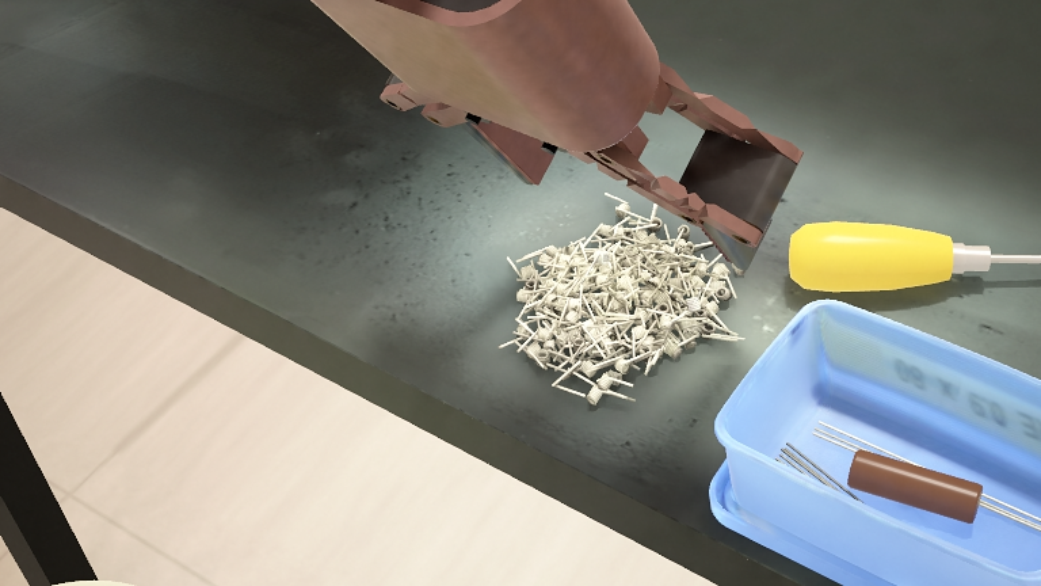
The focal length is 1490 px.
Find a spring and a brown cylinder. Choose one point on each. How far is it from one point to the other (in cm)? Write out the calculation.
Spring: pixel (709, 327), depth ≈ 54.2 cm
Brown cylinder: pixel (910, 487), depth ≈ 46.7 cm
Gap across the image ≈ 7.2 cm
Depth gap = 54.2 - 46.7 = 7.5 cm
Total distance = √(gap across the image² + depth gap²) = √(7.2² + 7.5²) = 10.4 cm
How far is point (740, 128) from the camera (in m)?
0.428
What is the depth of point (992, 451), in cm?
48.3
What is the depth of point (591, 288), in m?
0.545
